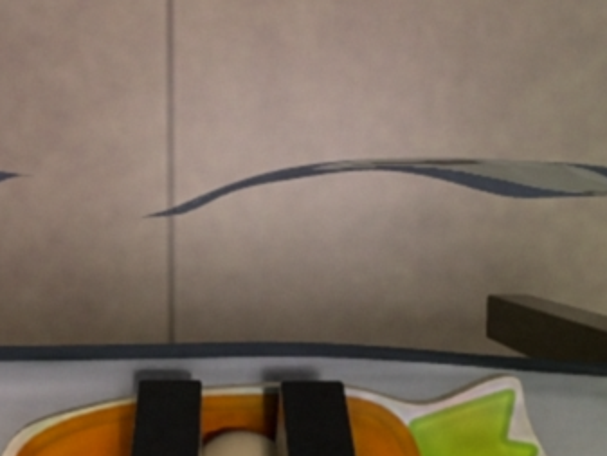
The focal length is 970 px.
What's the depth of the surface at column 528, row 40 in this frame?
891 mm
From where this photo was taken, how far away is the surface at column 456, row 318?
890 mm
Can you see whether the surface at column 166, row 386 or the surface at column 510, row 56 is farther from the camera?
the surface at column 510, row 56
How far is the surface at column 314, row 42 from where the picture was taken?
873 mm
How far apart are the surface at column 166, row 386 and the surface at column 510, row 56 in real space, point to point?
820 mm
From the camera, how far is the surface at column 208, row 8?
864 mm
